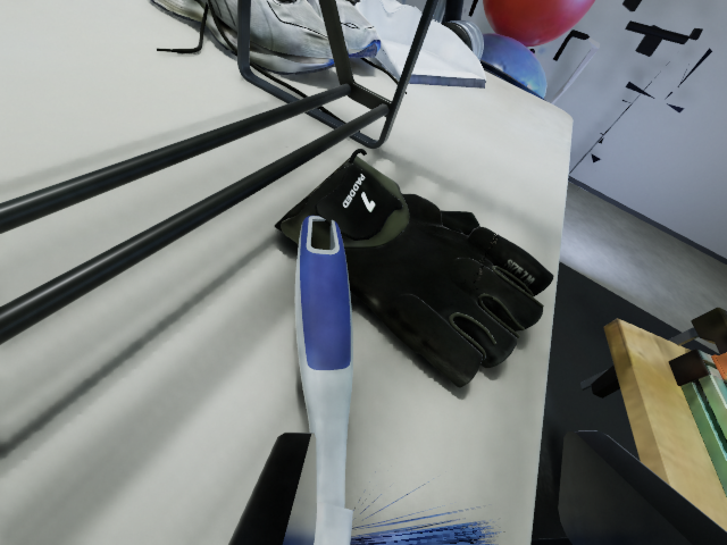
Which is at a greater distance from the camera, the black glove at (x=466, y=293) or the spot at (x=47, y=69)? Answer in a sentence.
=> Of the two, the black glove at (x=466, y=293) and the spot at (x=47, y=69), the farther is the spot at (x=47, y=69).
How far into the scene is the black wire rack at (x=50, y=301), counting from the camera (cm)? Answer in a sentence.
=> The black wire rack at (x=50, y=301) is at a depth of 10.0 cm.
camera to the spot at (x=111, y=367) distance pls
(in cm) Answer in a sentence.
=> The camera is separated from the spot at (x=111, y=367) by 13.2 cm.
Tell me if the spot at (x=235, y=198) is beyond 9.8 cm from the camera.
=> yes
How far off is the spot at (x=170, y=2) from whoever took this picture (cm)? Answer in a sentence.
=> The distance between the camera and the spot at (x=170, y=2) comes out to 38.4 cm.
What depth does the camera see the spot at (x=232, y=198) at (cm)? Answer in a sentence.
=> From where the picture was taken, the spot at (x=232, y=198) is about 15.4 cm away.
